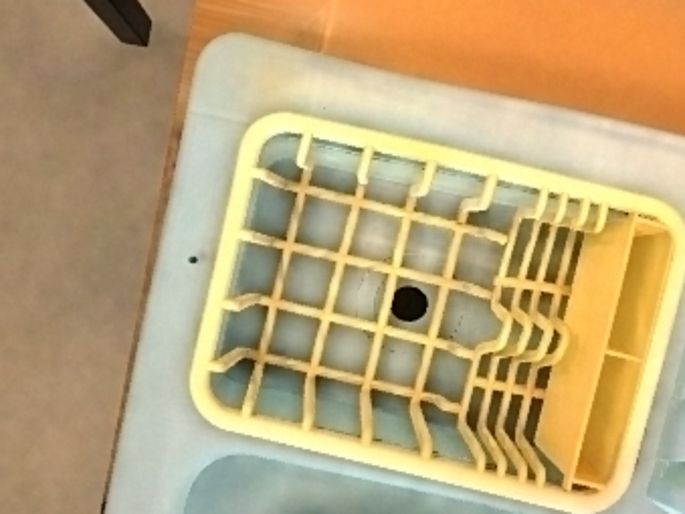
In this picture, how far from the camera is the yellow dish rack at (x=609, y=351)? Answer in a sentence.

Its depth is about 35.5 cm.

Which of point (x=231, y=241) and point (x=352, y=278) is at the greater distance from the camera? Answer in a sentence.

Point (x=352, y=278) is further away.

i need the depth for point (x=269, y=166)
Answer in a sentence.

I'd say 40.6 cm.

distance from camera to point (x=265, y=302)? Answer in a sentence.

Point (x=265, y=302) sits about 40.1 cm away.

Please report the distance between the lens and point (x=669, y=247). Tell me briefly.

Close to 35.4 cm.

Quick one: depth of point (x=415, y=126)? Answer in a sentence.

It's about 35.6 cm away.

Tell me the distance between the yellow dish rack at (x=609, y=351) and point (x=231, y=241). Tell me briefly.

Looks like 15.8 cm.

